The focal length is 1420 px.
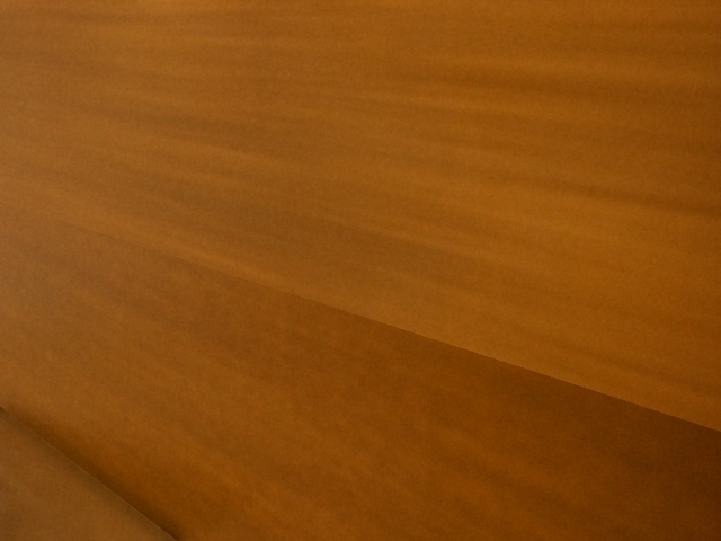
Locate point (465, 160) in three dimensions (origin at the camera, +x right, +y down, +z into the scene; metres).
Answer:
(0.013, -0.013, 0.172)

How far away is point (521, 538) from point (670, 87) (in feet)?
0.184

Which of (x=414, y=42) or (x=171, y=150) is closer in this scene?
(x=414, y=42)

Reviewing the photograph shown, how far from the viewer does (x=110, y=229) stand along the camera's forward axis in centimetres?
27.1

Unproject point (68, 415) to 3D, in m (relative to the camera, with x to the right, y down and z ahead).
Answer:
(-0.061, 0.030, 0.294)

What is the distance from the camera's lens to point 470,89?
0.171 meters

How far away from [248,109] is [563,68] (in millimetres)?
76

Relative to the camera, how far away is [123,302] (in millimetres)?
266

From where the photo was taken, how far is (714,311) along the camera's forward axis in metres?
0.138

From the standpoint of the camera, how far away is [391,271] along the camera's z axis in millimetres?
187

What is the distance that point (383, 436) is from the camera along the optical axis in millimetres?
190

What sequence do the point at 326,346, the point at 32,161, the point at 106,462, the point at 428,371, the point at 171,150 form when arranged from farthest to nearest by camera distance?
the point at 32,161
the point at 106,462
the point at 171,150
the point at 326,346
the point at 428,371

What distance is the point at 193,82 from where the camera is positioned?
0.237m

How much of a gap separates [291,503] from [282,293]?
3.1 centimetres

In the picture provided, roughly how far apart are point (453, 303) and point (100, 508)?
11.4cm

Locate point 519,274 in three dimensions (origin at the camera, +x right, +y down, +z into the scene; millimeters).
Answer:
(18, 0, 164)

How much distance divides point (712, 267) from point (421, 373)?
2.08 inches

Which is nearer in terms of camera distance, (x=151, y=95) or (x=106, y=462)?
(x=151, y=95)

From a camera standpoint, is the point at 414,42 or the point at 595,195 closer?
the point at 595,195

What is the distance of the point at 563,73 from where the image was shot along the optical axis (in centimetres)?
15.6

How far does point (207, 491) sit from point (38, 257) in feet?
0.299

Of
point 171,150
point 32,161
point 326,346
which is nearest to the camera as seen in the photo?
point 326,346

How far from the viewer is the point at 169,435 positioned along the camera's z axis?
0.250 m
